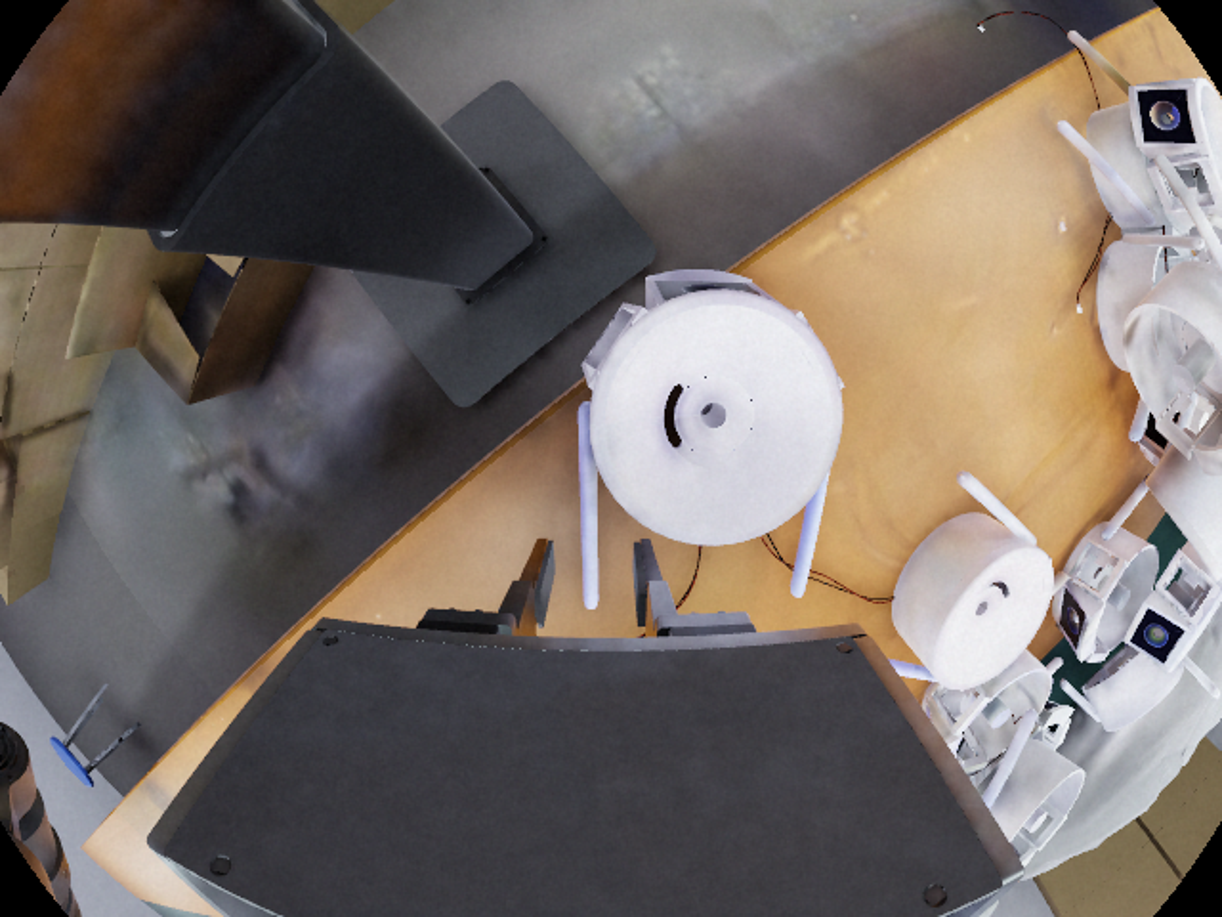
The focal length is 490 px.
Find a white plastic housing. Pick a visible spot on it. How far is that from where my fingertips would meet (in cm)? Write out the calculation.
Where the fingertips would meet: pixel (593, 555), depth ≈ 20.5 cm
White plastic housing: pixel (730, 426), depth ≈ 19.0 cm
Forward = object depth - fingertip depth = 19.0 - 20.5 = -1.5 cm
Right of the fingertips ≈ 5.5 cm
Down from the fingertips ≈ -5.4 cm
Straight-line distance = √(forward² + right² + down²) = √((-1.5)² + 5.5² + (-5.4)²) = 7.9 cm
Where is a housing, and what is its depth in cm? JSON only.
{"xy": [1133, 635], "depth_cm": 20.0}
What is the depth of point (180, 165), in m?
0.14
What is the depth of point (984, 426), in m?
0.23
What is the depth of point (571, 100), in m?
0.78
